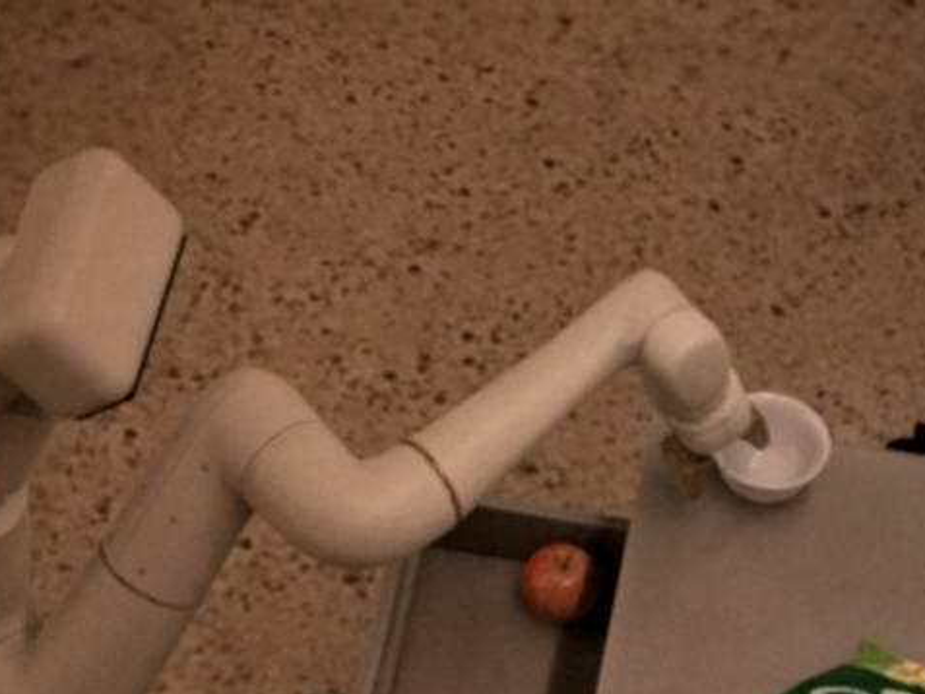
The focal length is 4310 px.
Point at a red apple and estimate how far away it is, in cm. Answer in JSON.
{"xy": [567, 596], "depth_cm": 446.6}
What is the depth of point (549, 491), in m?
5.344
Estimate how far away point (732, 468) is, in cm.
435.3
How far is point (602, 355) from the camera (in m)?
4.024
